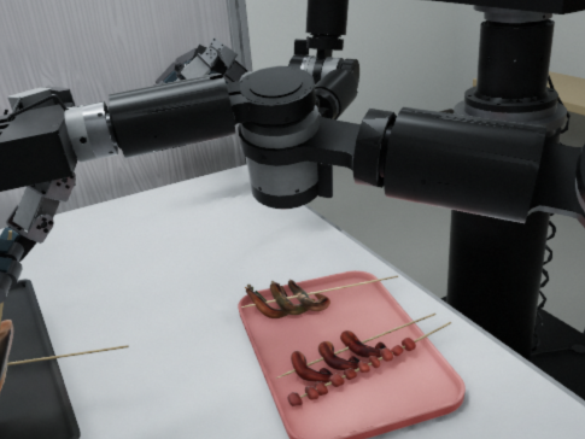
Please give distance of the brown shrimp skewer near [265, 309] from the red meat skewer near [408, 343]. (Unit: cm) Roughly is fine. Number only. -> 21
i need the depth for the brown shrimp skewer near [265, 309]
(Unit: cm) Roughly is fine. Number only. -> 83
Which is the more distant of point [537, 433] and the red meat skewer near [408, 343]? -> red meat skewer near [408, 343]
Camera-to-point [174, 16] range? (Unit: cm) Roughly is fine. Number only. -> 123
